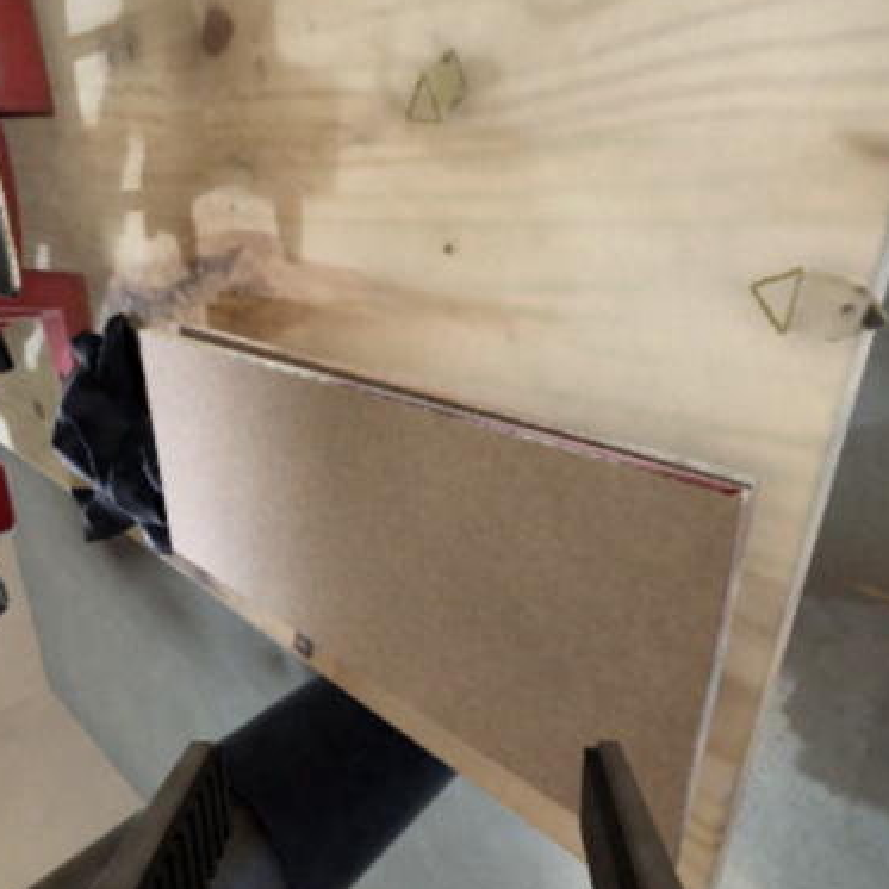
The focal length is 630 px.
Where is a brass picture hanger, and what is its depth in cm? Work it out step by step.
Location: (449, 91)
Opposite edges: (408, 121), (462, 68)
Size in the image = √((462 − 408)² + (121 − 68)²) = 76 px
Actual size ≈ 2.7 cm
Depth = focal length × actual size / size in the image = 630 × 2.7 / 76 = 22.4 cm
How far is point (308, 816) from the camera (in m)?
0.527
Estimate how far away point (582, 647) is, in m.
0.190
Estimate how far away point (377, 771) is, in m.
0.580
